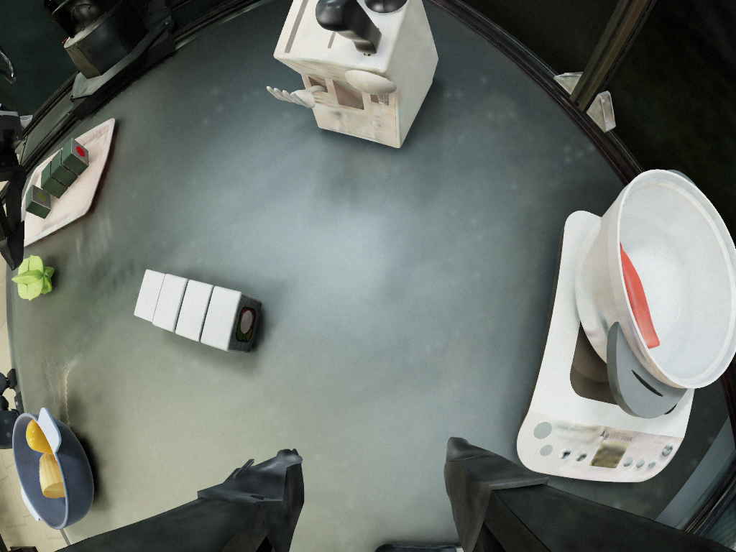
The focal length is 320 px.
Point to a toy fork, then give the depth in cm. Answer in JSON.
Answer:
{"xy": [304, 96], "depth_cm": 18.7}

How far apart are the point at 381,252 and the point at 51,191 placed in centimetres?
43.0

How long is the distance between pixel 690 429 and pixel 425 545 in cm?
25.6

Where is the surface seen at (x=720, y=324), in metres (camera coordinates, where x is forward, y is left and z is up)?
(0.117, -0.225, -0.031)

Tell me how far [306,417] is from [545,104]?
1.140ft

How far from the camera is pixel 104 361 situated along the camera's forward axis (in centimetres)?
22.5

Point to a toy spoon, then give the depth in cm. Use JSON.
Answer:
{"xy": [382, 87], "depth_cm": 15.8}

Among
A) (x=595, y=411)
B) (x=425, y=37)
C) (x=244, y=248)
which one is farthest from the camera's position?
(x=244, y=248)

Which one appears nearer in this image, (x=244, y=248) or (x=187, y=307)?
(x=187, y=307)

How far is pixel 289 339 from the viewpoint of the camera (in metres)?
0.219

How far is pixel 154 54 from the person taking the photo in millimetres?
310

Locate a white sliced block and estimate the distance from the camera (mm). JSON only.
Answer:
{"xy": [169, 310], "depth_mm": 191}

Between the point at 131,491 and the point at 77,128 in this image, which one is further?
the point at 77,128

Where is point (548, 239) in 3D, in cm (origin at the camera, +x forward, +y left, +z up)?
(22.2, -13.9, 2.8)

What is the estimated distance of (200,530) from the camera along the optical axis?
34 millimetres

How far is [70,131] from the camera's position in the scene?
1.079 feet

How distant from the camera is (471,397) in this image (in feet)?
0.652

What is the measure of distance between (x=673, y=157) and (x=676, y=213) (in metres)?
0.085

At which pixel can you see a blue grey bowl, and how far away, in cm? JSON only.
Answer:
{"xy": [82, 476], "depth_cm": 16.9}

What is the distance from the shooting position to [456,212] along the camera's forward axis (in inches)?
9.17

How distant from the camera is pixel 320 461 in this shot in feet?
0.639
